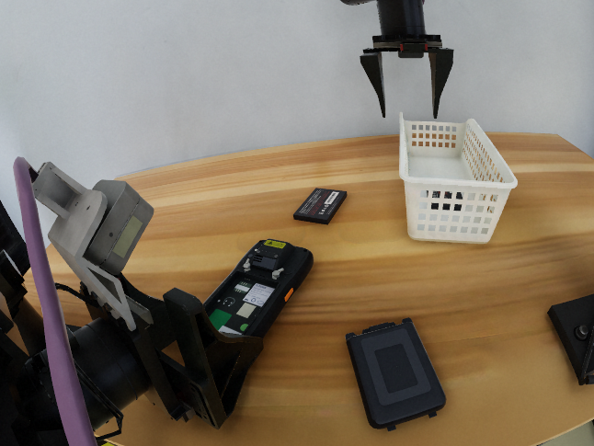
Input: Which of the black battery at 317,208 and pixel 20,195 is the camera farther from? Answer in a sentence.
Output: Of the black battery at 317,208 and pixel 20,195, the one with the larger depth is the black battery at 317,208.
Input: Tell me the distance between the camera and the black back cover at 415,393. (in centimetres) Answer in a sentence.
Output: The picture puts the black back cover at 415,393 at a depth of 17.1 centimetres.
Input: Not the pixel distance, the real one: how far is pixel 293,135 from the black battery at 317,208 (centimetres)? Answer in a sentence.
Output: The distance from pixel 293,135 to the black battery at 317,208 is 29.2 centimetres.
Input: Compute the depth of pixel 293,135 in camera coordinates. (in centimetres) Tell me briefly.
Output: In camera coordinates, pixel 293,135 has a depth of 62.3 centimetres.
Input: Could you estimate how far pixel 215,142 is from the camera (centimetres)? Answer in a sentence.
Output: Relative to the camera, pixel 215,142 sits at a depth of 64.3 centimetres.
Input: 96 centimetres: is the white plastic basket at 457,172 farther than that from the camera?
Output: Nope
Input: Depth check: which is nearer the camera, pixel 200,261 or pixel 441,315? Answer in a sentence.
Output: Weighing pixel 200,261 against pixel 441,315 for camera distance, the nearer is pixel 441,315.
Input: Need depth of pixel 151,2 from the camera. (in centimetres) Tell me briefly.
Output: The depth at pixel 151,2 is 45.4 centimetres.
